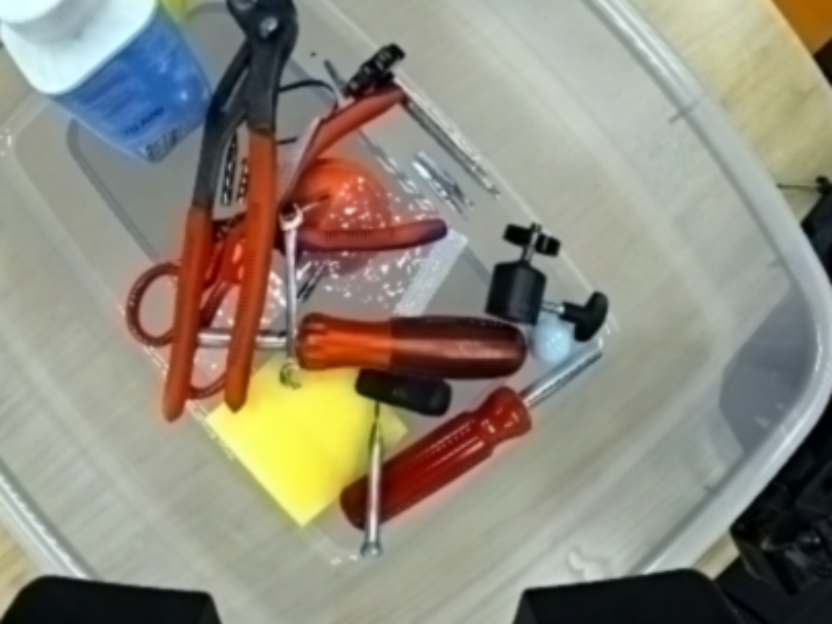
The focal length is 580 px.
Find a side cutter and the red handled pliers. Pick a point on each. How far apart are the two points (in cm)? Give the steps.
Side cutter: pixel (379, 239), depth ~ 27.4 cm
Red handled pliers: pixel (270, 27), depth ~ 27.4 cm
Offset across the image ~ 12.8 cm
Depth offset = 27.4 - 27.4 = 0.0 cm
Straight-line distance = sqrt(offset across the image**2 + depth offset**2) = sqrt(12.8**2 + 0.0**2) = 12.8 cm
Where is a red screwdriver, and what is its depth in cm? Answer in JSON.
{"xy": [429, 466], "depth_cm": 27.6}
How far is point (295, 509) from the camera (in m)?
0.292
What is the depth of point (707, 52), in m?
0.298
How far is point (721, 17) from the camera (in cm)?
29.8
